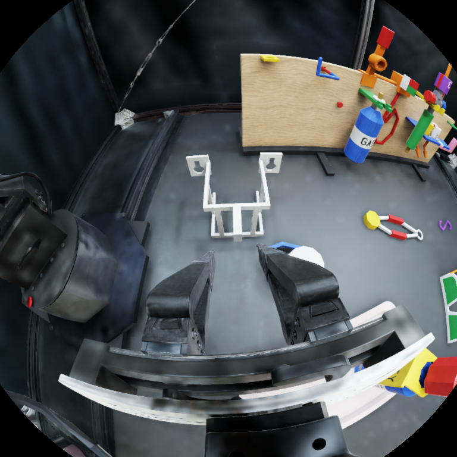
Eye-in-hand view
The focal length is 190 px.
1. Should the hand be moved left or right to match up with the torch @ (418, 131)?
Looks like right.
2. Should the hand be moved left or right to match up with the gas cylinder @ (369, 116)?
Looks like right.
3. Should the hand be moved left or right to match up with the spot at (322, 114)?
Looks like right.
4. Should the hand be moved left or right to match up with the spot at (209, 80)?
Looks like left.
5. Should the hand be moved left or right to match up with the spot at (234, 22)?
Looks like right.
